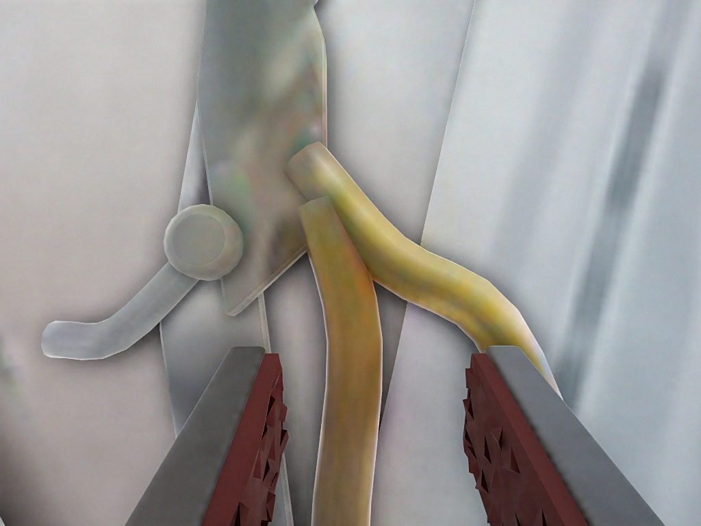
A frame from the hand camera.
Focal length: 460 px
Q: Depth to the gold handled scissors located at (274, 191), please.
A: Estimated at 0.092 metres.
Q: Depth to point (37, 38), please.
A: Estimated at 0.105 metres.
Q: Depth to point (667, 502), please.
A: Estimated at 0.092 metres.
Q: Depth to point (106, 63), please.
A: Estimated at 0.105 metres.
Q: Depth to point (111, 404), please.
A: Estimated at 0.095 metres.
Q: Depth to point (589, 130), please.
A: Estimated at 0.101 metres.
